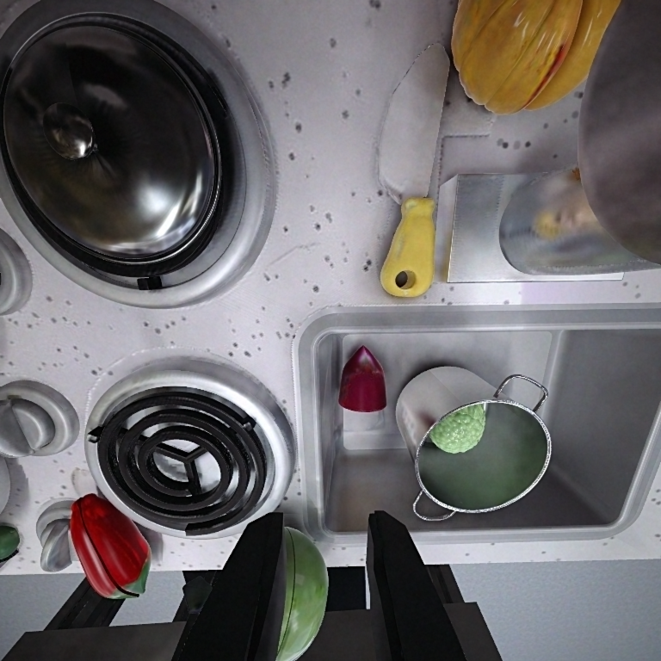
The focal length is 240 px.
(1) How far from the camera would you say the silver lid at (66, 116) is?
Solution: 8.3 cm, roughly.
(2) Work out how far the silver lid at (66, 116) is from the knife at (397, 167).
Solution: Estimated: 13.0 cm.
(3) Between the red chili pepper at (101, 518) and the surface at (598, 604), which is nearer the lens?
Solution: the red chili pepper at (101, 518)
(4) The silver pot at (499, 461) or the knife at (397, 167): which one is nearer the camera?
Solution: The knife is the nearer one.
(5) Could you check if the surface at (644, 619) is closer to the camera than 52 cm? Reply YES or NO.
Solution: NO
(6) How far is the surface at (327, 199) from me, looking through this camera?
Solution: Looks like 12.6 cm.
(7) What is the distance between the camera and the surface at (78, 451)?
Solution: The depth is 16.4 cm.
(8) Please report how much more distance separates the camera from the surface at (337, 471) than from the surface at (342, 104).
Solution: My estimate is 11.2 cm.
